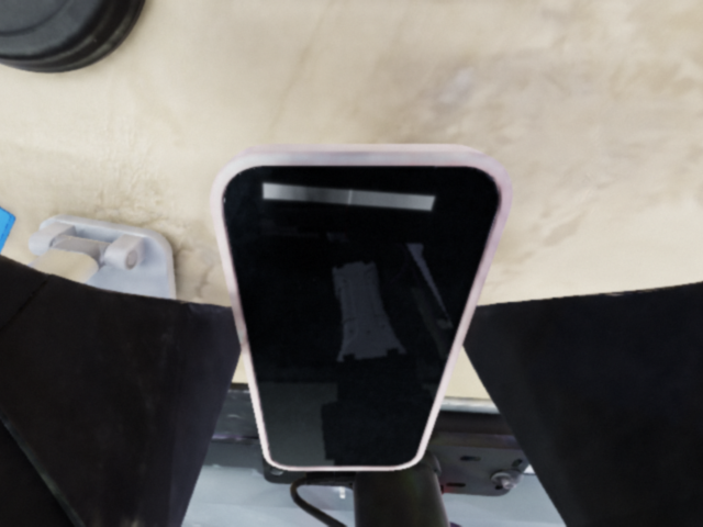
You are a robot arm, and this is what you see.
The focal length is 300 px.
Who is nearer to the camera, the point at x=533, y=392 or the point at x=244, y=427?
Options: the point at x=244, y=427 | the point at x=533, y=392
the point at x=533, y=392
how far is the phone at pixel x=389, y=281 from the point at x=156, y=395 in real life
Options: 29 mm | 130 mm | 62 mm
62 mm
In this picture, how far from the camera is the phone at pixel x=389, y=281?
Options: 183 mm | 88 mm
88 mm
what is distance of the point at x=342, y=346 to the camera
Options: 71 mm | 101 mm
101 mm
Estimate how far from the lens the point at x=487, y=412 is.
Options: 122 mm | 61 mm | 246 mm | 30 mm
246 mm
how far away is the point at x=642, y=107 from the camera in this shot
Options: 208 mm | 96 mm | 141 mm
141 mm
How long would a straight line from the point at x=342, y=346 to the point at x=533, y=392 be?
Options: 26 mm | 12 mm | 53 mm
53 mm
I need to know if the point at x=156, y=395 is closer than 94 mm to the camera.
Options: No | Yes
Yes
